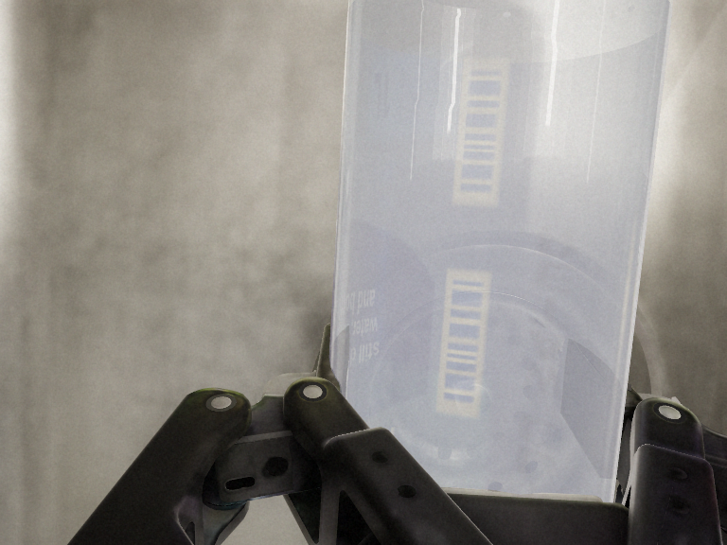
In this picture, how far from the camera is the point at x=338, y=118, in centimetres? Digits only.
17.4
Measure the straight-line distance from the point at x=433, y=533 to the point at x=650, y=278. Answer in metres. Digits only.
0.138
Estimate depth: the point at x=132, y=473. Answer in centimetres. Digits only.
9.3
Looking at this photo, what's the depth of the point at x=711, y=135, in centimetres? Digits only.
17.9
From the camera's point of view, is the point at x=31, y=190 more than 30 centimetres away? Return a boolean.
false
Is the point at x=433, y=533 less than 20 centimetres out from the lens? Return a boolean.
true
